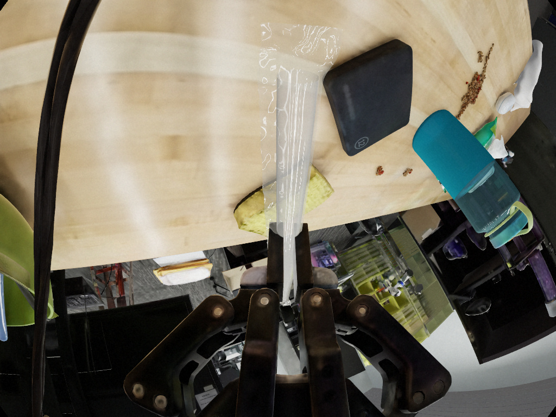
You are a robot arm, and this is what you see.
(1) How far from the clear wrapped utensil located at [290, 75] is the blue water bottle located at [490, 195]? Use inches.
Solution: 12.2
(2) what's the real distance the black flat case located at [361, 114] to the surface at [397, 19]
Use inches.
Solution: 4.0
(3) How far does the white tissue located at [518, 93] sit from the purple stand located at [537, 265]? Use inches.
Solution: 27.7
